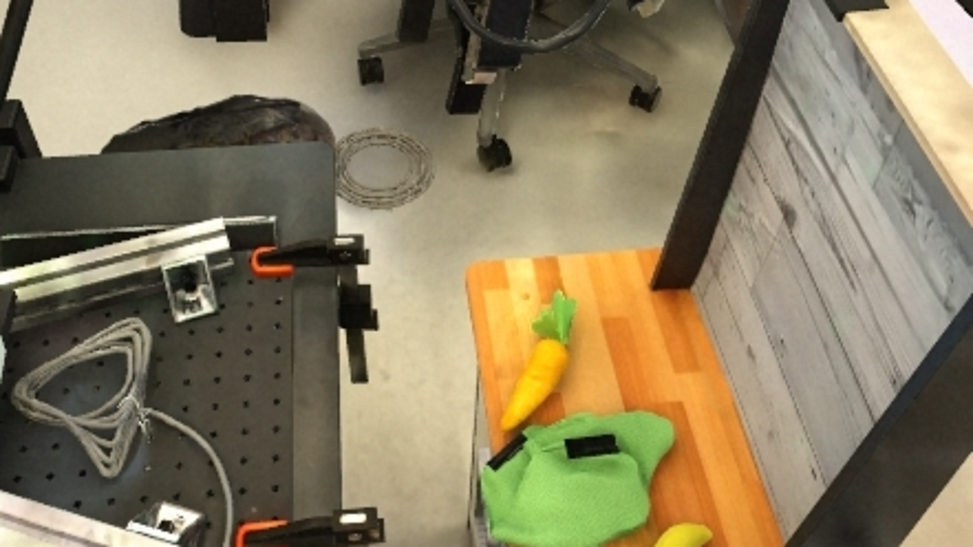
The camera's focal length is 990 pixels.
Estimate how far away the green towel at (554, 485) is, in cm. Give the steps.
Actual span: about 15.8 cm
Endpoints: (481, 489), (650, 482)
Apparent span = sqrt((650 - 481)^2 + (489 - 482)^2) = 169 px
Depth = focal length * actual span / apparent span = 990 * 15.8 / 169 = 92.6 cm
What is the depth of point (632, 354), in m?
1.026
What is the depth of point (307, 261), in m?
0.916
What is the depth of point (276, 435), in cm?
80.2
